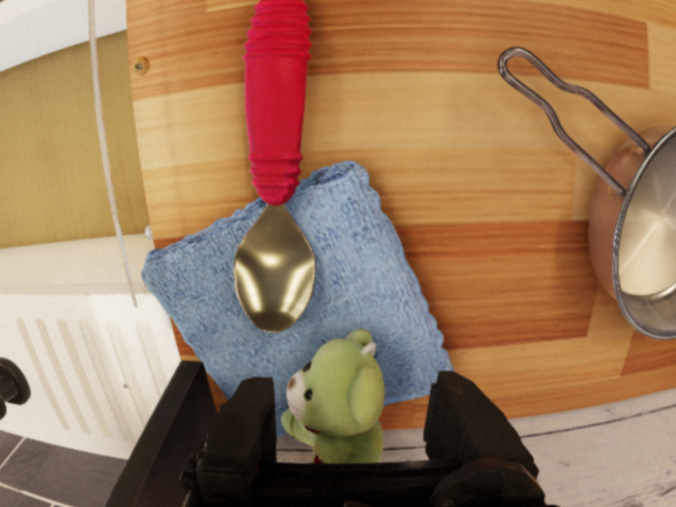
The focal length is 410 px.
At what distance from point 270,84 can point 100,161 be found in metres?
0.20

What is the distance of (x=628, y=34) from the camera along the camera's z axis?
0.416 ft

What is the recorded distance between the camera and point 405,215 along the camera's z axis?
15.9 cm

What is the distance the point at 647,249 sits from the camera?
0.16 meters

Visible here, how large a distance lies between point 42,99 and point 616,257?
361 mm

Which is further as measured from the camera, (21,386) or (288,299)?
(21,386)

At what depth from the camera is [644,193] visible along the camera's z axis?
14.9 centimetres

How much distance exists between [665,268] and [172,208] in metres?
0.23

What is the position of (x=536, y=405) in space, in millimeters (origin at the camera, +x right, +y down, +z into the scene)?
(104, 80, 190)

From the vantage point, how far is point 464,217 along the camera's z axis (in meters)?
0.16

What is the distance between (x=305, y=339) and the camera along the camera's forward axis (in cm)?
17.1

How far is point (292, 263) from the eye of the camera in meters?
0.16

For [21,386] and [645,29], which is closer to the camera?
[645,29]

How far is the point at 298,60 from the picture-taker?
0.13 metres

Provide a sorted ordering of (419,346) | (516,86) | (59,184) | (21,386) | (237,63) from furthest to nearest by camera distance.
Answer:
(59,184) > (21,386) > (419,346) > (237,63) > (516,86)

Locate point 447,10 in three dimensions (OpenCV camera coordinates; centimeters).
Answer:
(4.1, -9.0, 13.1)

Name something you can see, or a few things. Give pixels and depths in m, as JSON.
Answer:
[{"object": "silver metal pot", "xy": [674, 235], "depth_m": 0.154}, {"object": "green plush toy", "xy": [340, 383], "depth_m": 0.135}, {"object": "spoon", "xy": [278, 55], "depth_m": 0.124}]
